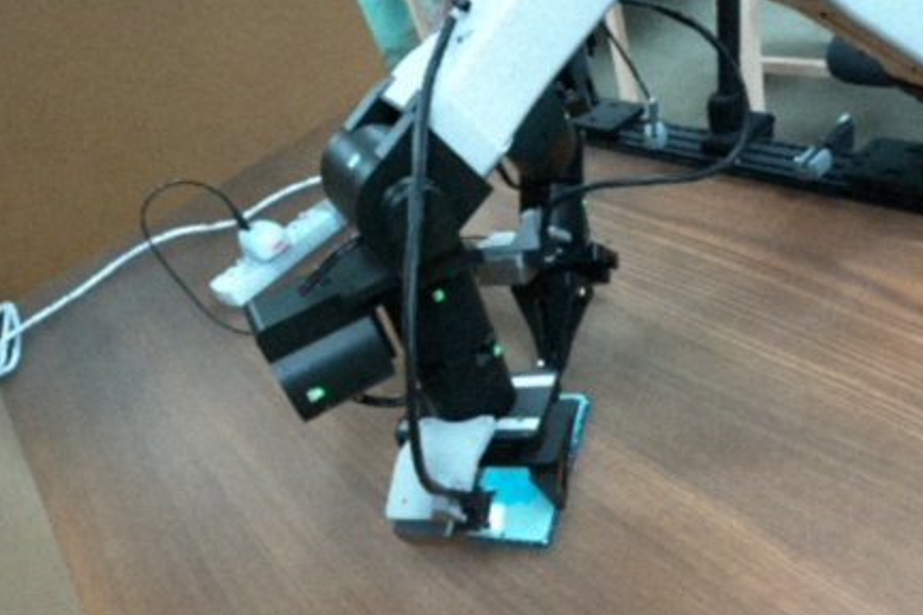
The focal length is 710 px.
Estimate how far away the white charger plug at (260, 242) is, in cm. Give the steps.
True size ≈ 6.1 cm
Endpoints: (239, 242), (290, 242)
Size in the image = 290 - 239 = 51 px
Distance from the camera = focal length · true size / size in the image = 710 · 6.1 / 51 = 84.9 cm
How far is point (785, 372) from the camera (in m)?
0.56
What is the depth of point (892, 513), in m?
0.45
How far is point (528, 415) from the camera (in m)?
0.45
